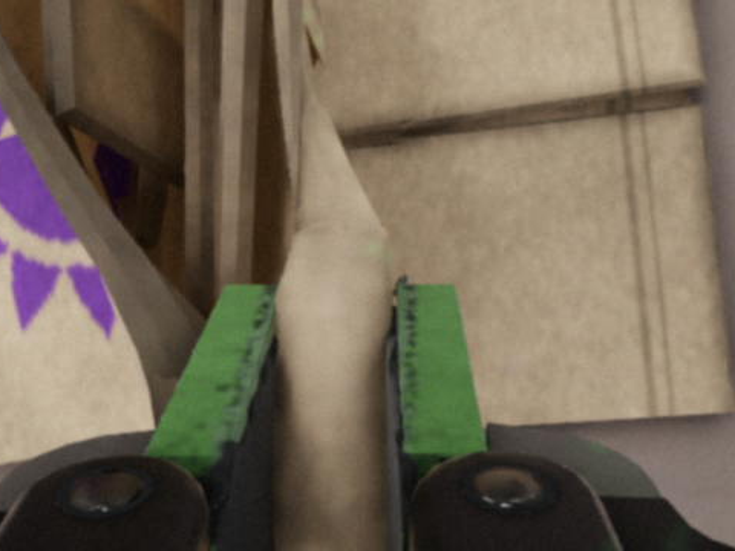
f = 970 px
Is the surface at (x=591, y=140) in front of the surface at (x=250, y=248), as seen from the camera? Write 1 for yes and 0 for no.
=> 0
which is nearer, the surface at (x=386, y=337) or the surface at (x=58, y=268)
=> Of the surface at (x=386, y=337) and the surface at (x=58, y=268), the lower depth value goes to the surface at (x=386, y=337).
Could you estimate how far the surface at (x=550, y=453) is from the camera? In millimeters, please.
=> The surface at (x=550, y=453) is at a depth of 74 millimetres.
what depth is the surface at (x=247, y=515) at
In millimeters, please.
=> The range from the camera to the surface at (x=247, y=515) is 72 millimetres.
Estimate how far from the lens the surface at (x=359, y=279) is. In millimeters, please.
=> In this image, the depth of the surface at (x=359, y=279) is roughly 93 millimetres.
